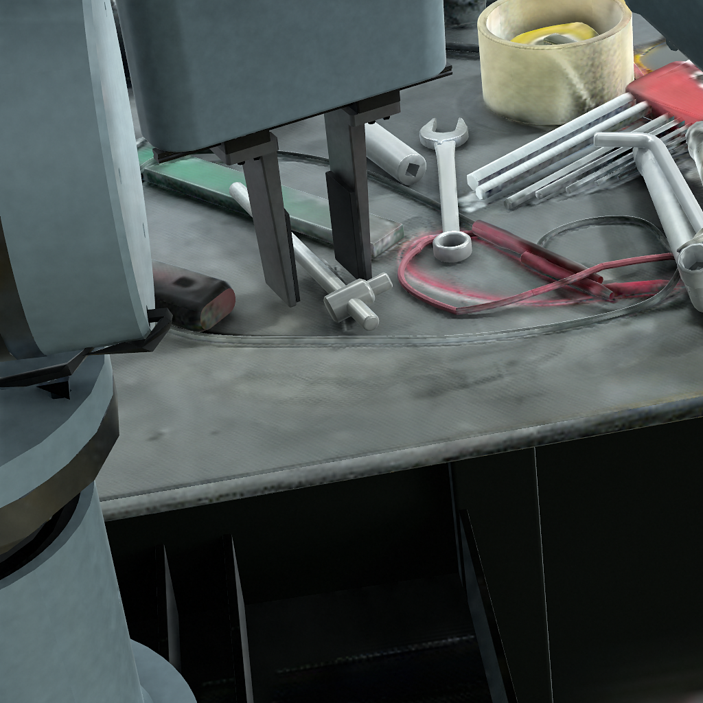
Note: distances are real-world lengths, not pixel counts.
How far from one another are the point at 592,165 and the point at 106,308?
2.053ft

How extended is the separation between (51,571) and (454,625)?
0.52 metres

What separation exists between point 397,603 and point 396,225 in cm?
20.4

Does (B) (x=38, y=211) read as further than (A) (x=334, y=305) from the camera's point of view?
No

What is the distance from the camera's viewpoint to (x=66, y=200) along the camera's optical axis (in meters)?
0.48

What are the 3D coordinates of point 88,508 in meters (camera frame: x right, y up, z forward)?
(-0.076, -0.046, 0.575)

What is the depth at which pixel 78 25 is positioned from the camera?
478 mm

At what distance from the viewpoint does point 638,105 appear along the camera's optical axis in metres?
1.12

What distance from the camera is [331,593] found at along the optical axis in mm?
1084

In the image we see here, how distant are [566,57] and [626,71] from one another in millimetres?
48

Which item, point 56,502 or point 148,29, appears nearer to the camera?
point 56,502

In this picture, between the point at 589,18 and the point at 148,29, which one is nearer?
the point at 148,29

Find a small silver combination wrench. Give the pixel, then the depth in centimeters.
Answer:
(448, 193), 108.0 centimeters

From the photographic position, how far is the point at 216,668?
1.04 metres

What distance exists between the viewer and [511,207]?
3.506ft

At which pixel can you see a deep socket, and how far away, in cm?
(404, 171), 109.9 cm

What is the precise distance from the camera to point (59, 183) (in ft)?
1.56

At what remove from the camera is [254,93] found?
0.92 meters

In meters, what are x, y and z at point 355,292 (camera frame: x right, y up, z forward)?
(0.002, 0.029, 0.984)
